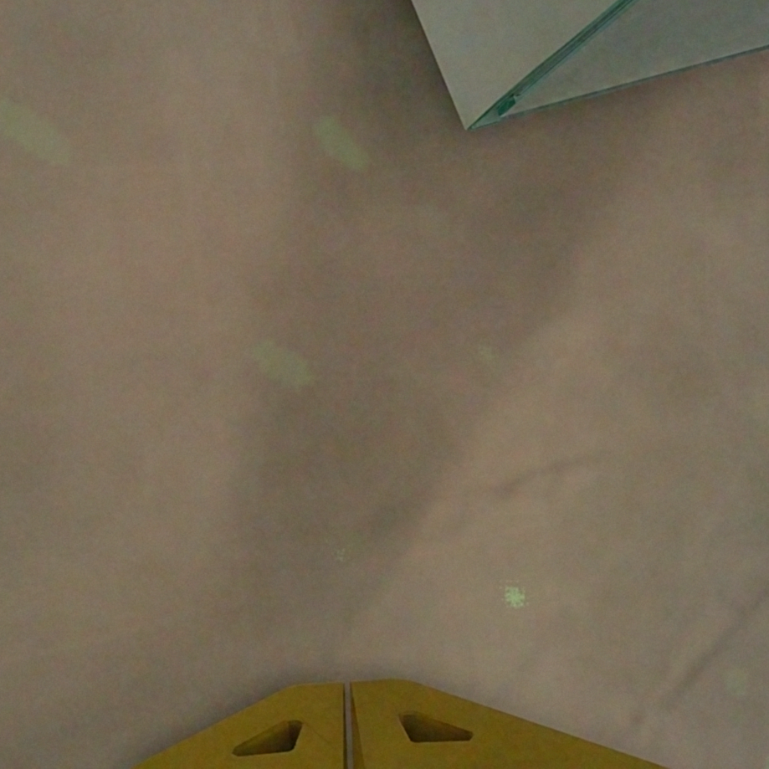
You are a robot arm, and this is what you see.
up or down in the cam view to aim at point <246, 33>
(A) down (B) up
(B) up
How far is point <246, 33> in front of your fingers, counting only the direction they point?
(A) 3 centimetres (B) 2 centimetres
(A) 3 centimetres
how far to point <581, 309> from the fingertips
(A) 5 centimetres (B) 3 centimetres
(A) 5 centimetres
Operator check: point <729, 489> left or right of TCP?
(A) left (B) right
(B) right
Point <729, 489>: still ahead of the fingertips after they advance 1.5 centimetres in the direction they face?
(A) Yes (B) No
(A) Yes
